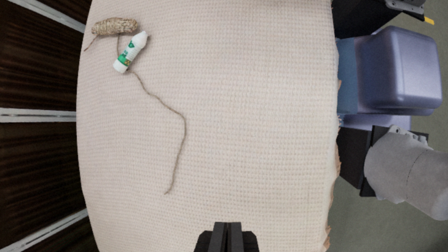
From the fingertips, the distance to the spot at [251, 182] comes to 339 mm.
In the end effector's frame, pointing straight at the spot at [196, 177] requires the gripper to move down.
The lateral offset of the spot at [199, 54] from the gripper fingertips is 77 mm left.
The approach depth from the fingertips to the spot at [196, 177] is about 340 mm.
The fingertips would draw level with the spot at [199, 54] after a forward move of 339 mm.
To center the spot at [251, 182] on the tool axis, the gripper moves 37 mm right and 82 mm down.
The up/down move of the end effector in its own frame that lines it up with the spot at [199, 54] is 197 mm up.
